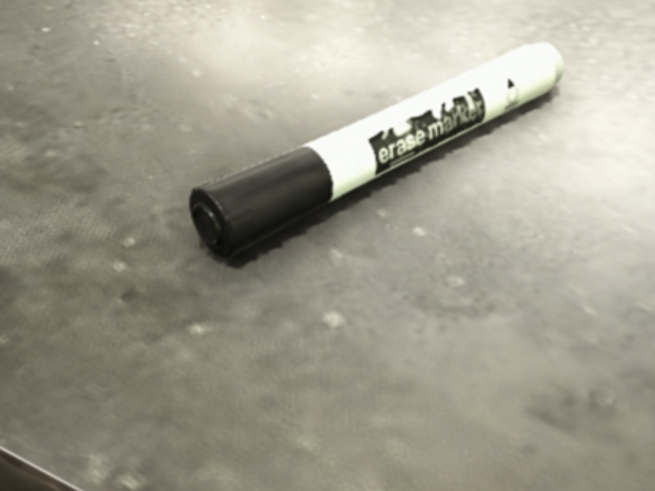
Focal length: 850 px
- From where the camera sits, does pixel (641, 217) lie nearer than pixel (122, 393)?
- Nope
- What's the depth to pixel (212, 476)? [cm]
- ~16.2 cm
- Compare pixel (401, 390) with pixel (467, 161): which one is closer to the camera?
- Pixel (401, 390)
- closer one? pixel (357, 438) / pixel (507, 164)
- Pixel (357, 438)
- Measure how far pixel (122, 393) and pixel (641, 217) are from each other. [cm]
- ~13.7 cm
